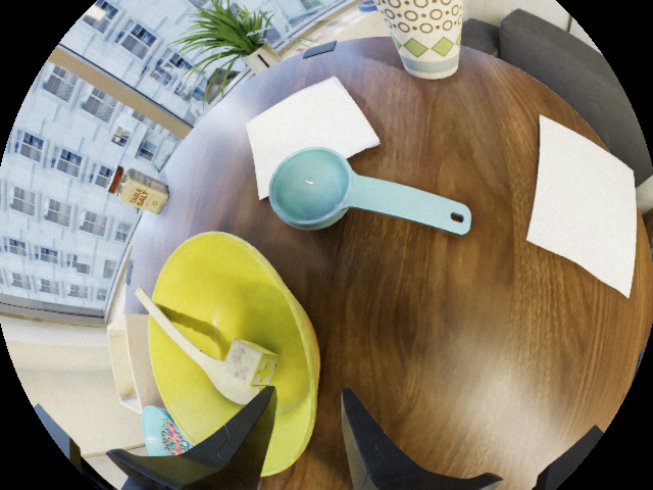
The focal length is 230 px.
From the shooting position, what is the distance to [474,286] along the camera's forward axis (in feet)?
0.415

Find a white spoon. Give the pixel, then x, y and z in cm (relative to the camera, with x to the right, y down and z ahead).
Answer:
(232, 388), at (-8.5, 12.9, 16.9)

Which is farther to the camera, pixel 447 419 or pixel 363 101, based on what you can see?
pixel 363 101

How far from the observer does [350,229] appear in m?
0.172

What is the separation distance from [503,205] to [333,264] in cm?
13.3

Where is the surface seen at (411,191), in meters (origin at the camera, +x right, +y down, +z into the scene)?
(0.055, -0.035, 0.140)

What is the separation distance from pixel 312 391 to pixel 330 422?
91mm

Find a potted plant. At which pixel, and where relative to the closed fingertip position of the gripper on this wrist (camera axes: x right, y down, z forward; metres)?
[227,31], offset (-0.259, -0.647, 0.296)

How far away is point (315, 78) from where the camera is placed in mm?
232

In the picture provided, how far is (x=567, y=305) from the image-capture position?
3.60 inches

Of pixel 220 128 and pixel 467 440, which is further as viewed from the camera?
pixel 220 128

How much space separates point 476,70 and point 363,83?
123mm

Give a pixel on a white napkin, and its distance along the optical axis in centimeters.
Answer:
(574,205), 9.7 centimeters

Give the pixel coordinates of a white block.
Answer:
(257, 370)

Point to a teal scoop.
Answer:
[302, 185]

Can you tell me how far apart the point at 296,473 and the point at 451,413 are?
15.1 centimetres

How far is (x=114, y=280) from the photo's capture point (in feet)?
2.704

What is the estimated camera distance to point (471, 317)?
0.123 meters

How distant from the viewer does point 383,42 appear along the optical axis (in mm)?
206

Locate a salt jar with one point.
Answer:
(130, 185)

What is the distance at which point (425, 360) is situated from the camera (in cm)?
12.9

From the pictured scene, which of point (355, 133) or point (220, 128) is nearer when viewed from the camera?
point (355, 133)

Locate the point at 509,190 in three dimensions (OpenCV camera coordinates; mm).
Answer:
(131, -39, 126)
